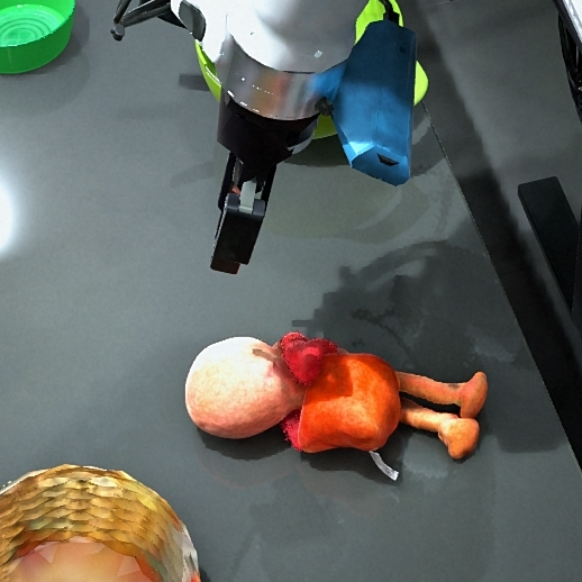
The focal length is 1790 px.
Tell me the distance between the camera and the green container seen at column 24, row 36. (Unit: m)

Roughly 1.8 meters.

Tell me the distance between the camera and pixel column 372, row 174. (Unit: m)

Roughly 1.2 meters.

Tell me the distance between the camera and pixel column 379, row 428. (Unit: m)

Roughly 1.4 meters.

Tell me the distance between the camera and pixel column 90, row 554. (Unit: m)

Roughly 1.4 meters.

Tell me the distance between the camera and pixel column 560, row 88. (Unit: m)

Roughly 2.9 meters.

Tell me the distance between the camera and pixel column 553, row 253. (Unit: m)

Roughly 2.6 meters.

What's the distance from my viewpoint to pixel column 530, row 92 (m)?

That's 2.9 meters.

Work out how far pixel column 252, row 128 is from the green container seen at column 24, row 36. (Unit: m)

Estimated: 0.6 meters.

